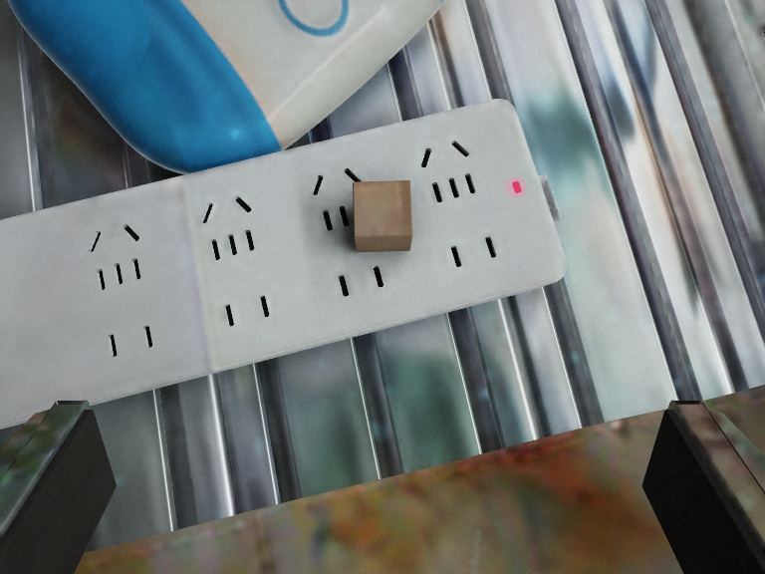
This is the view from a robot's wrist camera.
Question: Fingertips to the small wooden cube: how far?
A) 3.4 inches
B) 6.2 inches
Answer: A)

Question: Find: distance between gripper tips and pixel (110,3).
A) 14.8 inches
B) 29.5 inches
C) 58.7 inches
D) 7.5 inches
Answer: D)

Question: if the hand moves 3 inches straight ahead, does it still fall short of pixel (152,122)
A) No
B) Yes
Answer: B)

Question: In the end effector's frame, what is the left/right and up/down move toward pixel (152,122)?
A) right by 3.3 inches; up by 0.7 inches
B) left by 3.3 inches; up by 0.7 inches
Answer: B)

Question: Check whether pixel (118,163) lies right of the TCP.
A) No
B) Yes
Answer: A)

